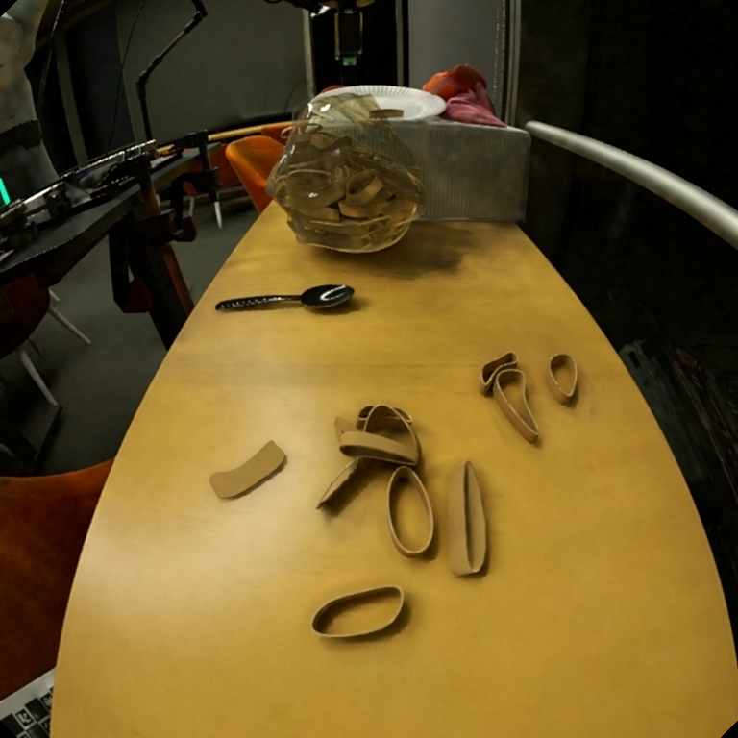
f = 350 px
Prompt: Which is nearer to us in this shot, the point at <67, 233> or the scattered rubber bands @ <366, 441>?
Response: the scattered rubber bands @ <366, 441>

Prompt: From the camera, how far is the point at <337, 643>, in meters? Round it.
Response: about 0.14 metres

Prompt: How far apart, point to point, are the point at <658, 567> and the point at <337, 643>, in meters? Round it.
Response: about 0.21 metres

Prompt: How far would I have to move to get from the rubber band pack @ <367, 186> to the point at <164, 244> in a straight line, in meters? Round it.
Response: about 0.29 metres

Prompt: what's the real distance the scattered rubber bands @ <366, 441> to the point at <67, 233>
I need it in meters. Round it.
Response: about 0.38 metres

Prompt: By how much does the camera's distance to the rubber band pack @ <367, 186> exceed its distance to the point at <506, 437>, in meters? Round it.
Response: about 0.10 metres

